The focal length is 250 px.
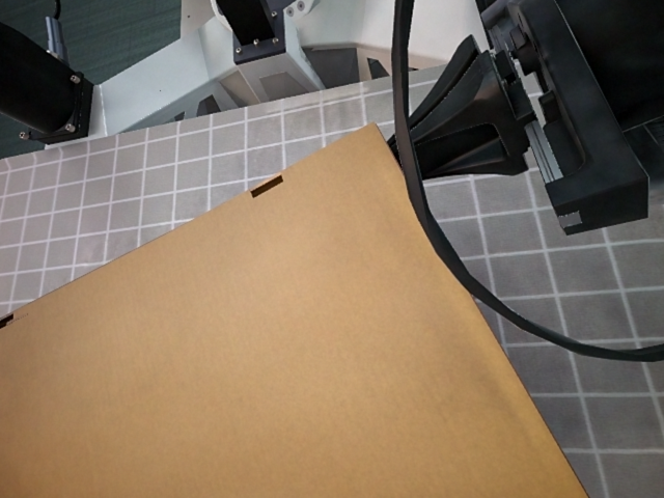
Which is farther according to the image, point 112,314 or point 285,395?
point 112,314

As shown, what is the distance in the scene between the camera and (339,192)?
0.403ft

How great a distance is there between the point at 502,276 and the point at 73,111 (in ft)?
1.85

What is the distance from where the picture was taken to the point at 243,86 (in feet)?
1.46

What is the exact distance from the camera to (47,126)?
33.1 centimetres

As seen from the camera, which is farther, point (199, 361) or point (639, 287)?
point (639, 287)

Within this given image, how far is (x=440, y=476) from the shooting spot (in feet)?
0.32

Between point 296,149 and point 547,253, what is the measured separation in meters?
0.27

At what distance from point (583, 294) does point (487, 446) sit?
19.2 cm

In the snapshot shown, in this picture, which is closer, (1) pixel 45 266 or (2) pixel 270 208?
(2) pixel 270 208

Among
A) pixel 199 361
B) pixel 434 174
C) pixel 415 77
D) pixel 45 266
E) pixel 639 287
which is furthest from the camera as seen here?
pixel 45 266

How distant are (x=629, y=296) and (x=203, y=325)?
0.32 meters

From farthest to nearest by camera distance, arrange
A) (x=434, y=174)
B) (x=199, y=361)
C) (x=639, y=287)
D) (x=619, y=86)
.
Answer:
(x=639, y=287) → (x=434, y=174) → (x=199, y=361) → (x=619, y=86)

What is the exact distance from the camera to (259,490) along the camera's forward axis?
0.359 ft

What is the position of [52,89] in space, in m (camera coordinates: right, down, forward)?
(-0.358, -0.204, 0.319)

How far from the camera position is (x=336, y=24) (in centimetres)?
38.2

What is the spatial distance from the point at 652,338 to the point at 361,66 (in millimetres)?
495

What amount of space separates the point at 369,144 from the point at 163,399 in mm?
163

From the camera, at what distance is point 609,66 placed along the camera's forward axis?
0.08 meters

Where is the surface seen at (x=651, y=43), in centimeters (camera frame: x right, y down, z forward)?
(9.4, -6.1, 7.4)

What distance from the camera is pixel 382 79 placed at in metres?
0.28

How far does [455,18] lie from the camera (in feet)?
0.93

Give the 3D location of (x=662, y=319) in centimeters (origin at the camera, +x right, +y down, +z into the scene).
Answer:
(26.0, 5.5, 19.6)
